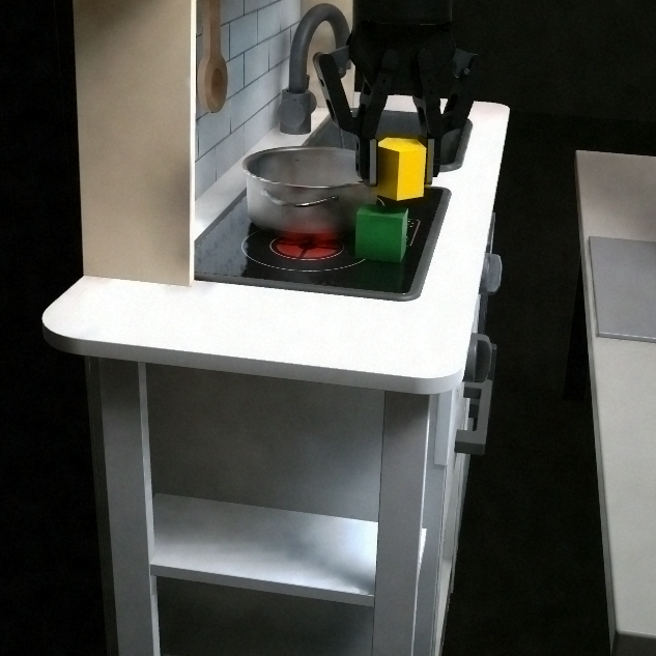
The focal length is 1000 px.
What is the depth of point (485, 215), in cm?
92.5
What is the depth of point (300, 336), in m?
0.674
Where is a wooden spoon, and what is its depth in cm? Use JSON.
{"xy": [215, 88], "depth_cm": 88.7}
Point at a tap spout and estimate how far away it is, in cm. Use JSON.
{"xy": [303, 47], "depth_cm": 113.4}
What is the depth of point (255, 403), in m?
0.770
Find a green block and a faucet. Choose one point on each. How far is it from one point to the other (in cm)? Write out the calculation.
Green block: pixel (387, 232), depth ≈ 78.9 cm
Faucet: pixel (292, 105), depth ≈ 114.3 cm
Gap in the image plane ≈ 19.0 cm
Depth gap = 114.3 - 78.9 = 35.4 cm
Total distance = √(gap in the image plane² + depth gap²) = √(19.0² + 35.4²) = 40.2 cm
